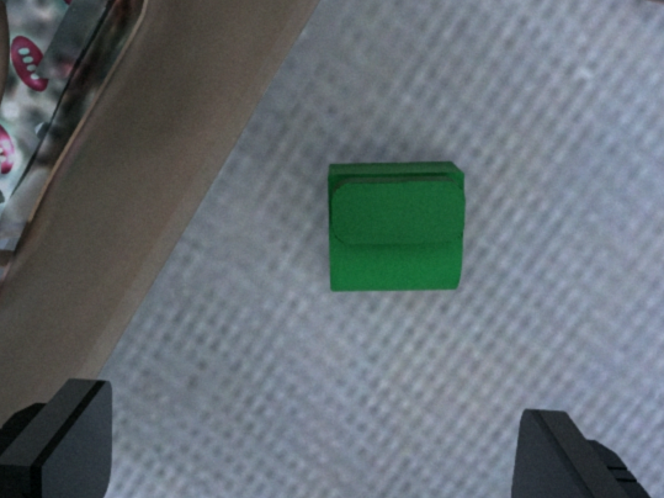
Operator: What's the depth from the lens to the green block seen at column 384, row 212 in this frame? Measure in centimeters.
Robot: 36.1 cm.
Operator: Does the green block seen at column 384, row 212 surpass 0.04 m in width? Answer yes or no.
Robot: yes
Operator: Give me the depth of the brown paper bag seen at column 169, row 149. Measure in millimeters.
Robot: About 226 mm.
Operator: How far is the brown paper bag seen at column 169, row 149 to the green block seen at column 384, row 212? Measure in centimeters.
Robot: Estimated: 15.3 cm.
